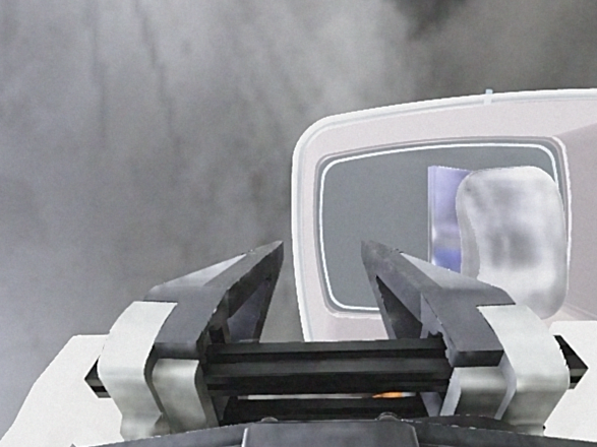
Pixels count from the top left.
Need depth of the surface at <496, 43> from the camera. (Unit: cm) 20.6
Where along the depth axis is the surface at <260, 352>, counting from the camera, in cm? 8.3
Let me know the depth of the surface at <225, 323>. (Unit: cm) 9.1
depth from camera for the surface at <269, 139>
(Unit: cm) 22.5
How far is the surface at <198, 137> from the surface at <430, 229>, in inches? 7.4
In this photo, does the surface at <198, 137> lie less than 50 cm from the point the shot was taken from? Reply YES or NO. YES
